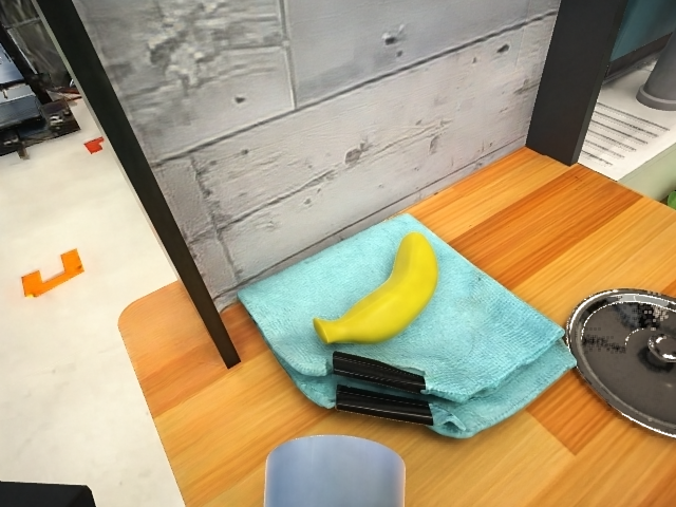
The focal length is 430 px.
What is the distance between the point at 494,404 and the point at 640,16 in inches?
15.39

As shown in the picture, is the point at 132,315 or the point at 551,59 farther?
the point at 551,59

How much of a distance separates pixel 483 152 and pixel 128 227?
3.854ft

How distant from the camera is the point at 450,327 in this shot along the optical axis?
0.264m

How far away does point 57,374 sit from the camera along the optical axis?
0.941 metres

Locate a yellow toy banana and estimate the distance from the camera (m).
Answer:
(414, 282), 0.252 m

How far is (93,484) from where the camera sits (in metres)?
0.773

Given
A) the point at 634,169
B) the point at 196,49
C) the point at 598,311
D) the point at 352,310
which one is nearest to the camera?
the point at 196,49

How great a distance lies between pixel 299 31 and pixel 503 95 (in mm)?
202

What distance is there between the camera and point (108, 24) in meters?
0.175

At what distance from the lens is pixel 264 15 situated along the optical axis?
21.0 cm

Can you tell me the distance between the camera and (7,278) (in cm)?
116.6

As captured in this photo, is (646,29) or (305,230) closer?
(305,230)

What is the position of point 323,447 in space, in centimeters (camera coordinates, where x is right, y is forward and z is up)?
(-0.4, 13.3, -6.0)

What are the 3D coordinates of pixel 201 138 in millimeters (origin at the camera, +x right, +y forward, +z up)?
(-72, 225, 60)

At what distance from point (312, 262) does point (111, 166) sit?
149.0 cm

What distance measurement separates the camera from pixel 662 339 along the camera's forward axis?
0.241m

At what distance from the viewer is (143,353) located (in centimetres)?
27.8
